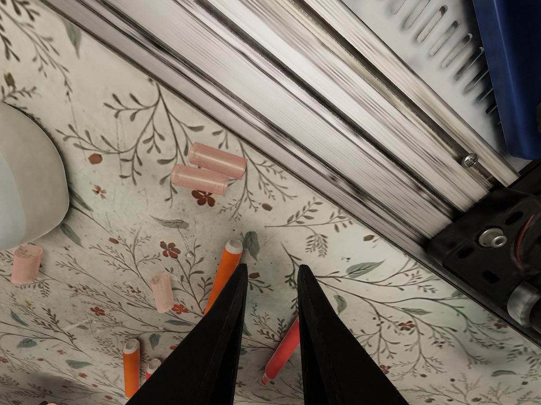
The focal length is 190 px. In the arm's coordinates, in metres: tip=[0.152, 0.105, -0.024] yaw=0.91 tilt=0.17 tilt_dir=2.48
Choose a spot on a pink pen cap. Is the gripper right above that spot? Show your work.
Pink pen cap: at (166, 299)
Where the gripper would land: (274, 222)
Offset right in the picture ≈ -0.094 m
Offset up in the picture ≈ -0.077 m
Picture right, in the arm's axes = (cos(yaw), sin(yaw)) = (cos(0.91), sin(0.91)) = (0.614, 0.790)
Picture up, in the arm's axes = (-sin(yaw), cos(yaw)) = (-0.790, 0.614)
Move = offset right × picture right + offset up × picture up = -0.094 × (0.614, 0.790) + (-0.077) × (-0.790, 0.614) = (0.003, -0.122) m
Target = tip + move = (0.152, 0.105) + (0.003, -0.122) = (0.155, -0.017) m
Distance to move = √(0.003² + (-0.122)²) = 0.122 m
Lined up (within 0.02 m)? 0.122 ≥ 0.02, so no
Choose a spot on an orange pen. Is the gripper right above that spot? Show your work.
Orange pen: at (131, 369)
Where the gripper would land: (274, 222)
Offset right in the picture ≈ -0.155 m
Offset up in the picture ≈ -0.187 m
Picture right, in the arm's axes = (cos(yaw), sin(yaw)) = (cos(0.91), sin(0.91)) = (0.614, 0.790)
Picture up, in the arm's axes = (-sin(yaw), cos(yaw)) = (-0.790, 0.614)
Move = offset right × picture right + offset up × picture up = -0.155 × (0.614, 0.790) + (-0.187) × (-0.790, 0.614) = (0.053, -0.237) m
Target = tip + move = (0.152, 0.105) + (0.053, -0.237) = (0.205, -0.132) m
Distance to move = √(0.053² + (-0.237)²) = 0.243 m
Lined up (within 0.02 m)? 0.243 ≥ 0.02, so no
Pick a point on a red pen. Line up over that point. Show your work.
Red pen: at (293, 340)
Where the gripper would land: (274, 222)
Offset right in the picture ≈ 0.024 m
Offset up in the picture ≈ -0.122 m
Picture right, in the arm's axes = (cos(yaw), sin(yaw)) = (cos(0.91), sin(0.91)) = (0.614, 0.790)
Picture up, in the arm's axes = (-sin(yaw), cos(yaw)) = (-0.790, 0.614)
Move = offset right × picture right + offset up × picture up = 0.024 × (0.614, 0.790) + (-0.122) × (-0.790, 0.614) = (0.111, -0.056) m
Target = tip + move = (0.152, 0.105) + (0.111, -0.056) = (0.263, 0.049) m
Distance to move = √(0.111² + (-0.056)²) = 0.124 m
Lined up to begin with (within 0.02 m)? 0.124 ≥ 0.02, so no
